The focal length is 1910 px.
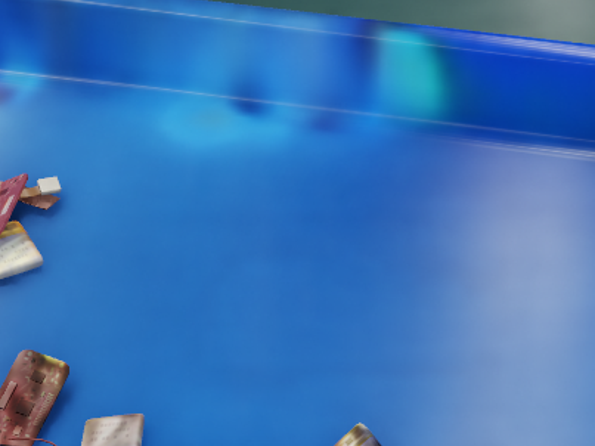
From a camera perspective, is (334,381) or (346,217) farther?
(346,217)

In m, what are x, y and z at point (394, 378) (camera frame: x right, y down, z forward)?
(0.027, 0.044, 0.536)

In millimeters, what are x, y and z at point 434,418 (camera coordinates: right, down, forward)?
(38, 53, 523)

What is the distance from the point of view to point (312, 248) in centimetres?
58.2

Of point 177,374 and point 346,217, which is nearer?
point 177,374

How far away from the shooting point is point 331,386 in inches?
21.14

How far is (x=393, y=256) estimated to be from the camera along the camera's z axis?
57.6 cm

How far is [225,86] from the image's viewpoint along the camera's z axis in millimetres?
643

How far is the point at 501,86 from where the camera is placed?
1.989ft

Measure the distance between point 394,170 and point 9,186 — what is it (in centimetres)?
12.4

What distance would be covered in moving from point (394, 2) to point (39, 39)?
12.7 centimetres

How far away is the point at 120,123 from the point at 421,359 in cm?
15.7

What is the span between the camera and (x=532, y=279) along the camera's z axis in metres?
0.561

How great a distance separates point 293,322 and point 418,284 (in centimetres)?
3.9

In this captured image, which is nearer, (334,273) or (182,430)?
(182,430)

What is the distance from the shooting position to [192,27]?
639 millimetres

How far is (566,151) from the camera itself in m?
0.603
